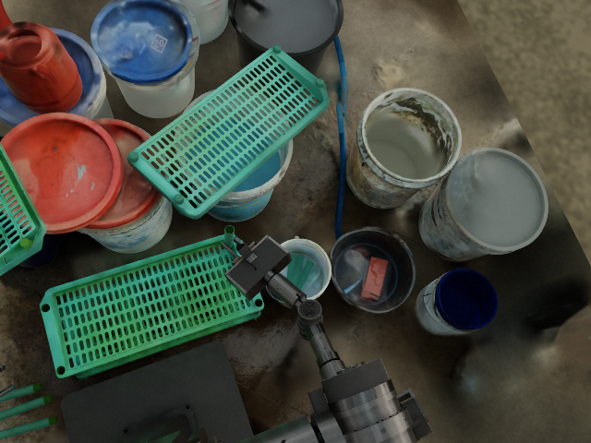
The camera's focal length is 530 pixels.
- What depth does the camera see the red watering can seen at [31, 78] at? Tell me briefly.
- Along the camera's viewing axis, the red watering can seen at [31, 78] is 1.21 m out.
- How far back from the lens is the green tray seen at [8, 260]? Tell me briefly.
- The green tray seen at [8, 260] lies at roughly 1.21 m from the camera.
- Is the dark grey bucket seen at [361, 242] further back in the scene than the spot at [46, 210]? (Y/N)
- Y.
